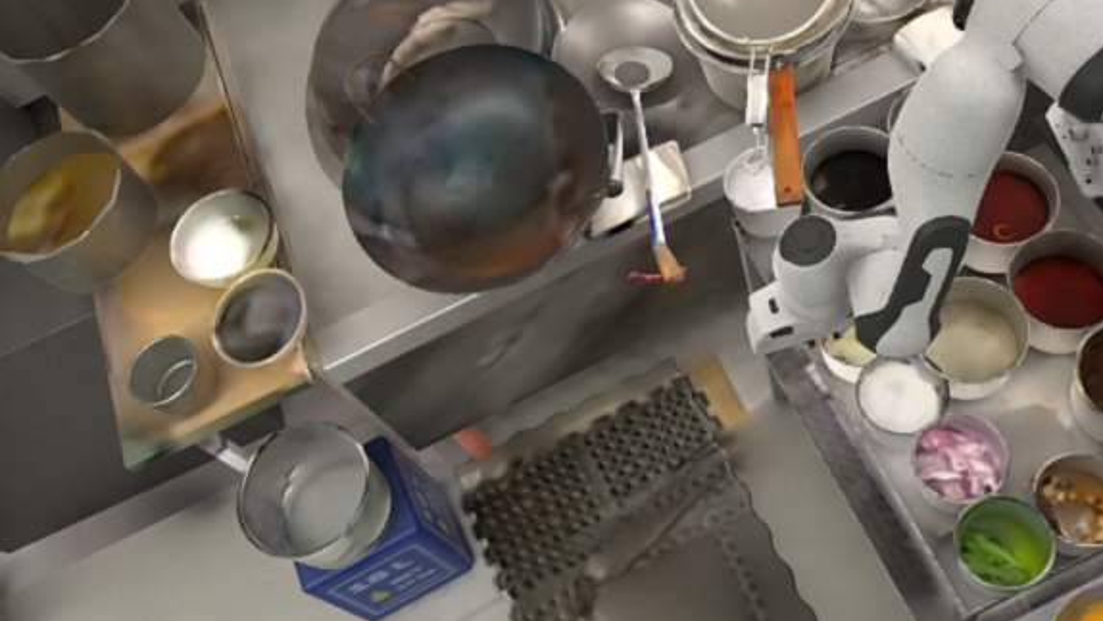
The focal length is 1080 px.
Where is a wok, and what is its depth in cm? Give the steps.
Position in the image: (469, 189)
Edges: (342, 169), (606, 169)
Apparent size = 606 - 342 = 264 px
Actual size ~ 42.9 cm
Distance from the camera = focal length * actual size / apparent size = 1080 * 42.9 / 264 = 175.5 cm
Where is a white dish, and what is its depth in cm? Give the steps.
Position in the image: (231, 220)
Edges: (173, 263), (272, 213)
Apparent size = sqrt((272 - 173)**2 + (263 - 213)**2) = 111 px
Actual size ~ 18.7 cm
Distance from the camera = focal length * actual size / apparent size = 1080 * 18.7 / 111 = 181.9 cm
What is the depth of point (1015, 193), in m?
1.60
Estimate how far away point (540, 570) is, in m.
2.34
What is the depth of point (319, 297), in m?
1.90
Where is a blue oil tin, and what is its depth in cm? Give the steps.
Position in the image: (431, 539)
Edges: (352, 614), (433, 478)
Apparent size = sqrt((433 - 352)**2 + (614 - 478)**2) = 158 px
Actual size ~ 32.9 cm
Distance from the camera = focal length * actual size / apparent size = 1080 * 32.9 / 158 = 224.9 cm
